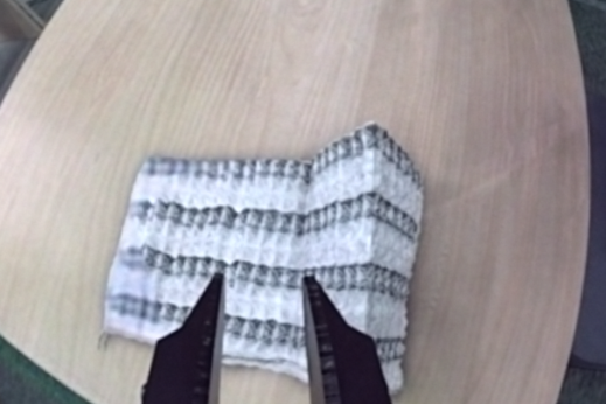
Moving forward 300 millimetres along where it's aimed, does the hand stay short of point (1, 215)? Yes or no?
=> No.
Tell me the sideways distance I'd have to cover to line up with point (5, 253). Don't use digits.
=> Left: two hundred forty-five millimetres.
Tool tip moves 100 millimetres along its heading. Still short of point (5, 253) afterwards? Yes or no?
=> Yes.
Which direction and how far sideways to align the fingertips with point (1, 215)? Don't use digits.
=> Left: two hundred sixty-one millimetres.
